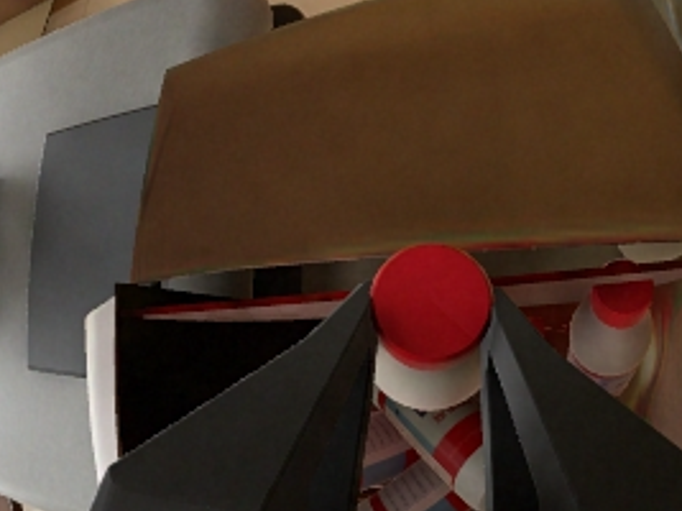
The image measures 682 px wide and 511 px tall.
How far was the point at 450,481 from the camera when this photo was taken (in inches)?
8.92

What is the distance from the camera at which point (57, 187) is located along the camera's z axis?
39.7cm

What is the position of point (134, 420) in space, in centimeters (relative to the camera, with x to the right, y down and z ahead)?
(-8.9, 6.8, 20.9)

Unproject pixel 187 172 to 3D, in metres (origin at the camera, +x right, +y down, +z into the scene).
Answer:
(-0.064, -0.034, 0.215)

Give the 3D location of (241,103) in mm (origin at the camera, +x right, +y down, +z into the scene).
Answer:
(-42, -62, 211)

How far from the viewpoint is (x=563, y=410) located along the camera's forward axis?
0.061m

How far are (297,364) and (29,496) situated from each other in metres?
0.460

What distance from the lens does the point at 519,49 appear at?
0.168 meters

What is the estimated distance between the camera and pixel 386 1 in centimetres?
19.3

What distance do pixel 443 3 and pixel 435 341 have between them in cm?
14.1

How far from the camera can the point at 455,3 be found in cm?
18.2

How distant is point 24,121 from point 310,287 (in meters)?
0.328

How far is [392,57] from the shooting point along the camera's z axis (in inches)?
7.33

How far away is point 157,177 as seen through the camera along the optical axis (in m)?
0.222

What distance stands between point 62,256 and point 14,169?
131 mm

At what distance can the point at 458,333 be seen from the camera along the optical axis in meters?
0.099
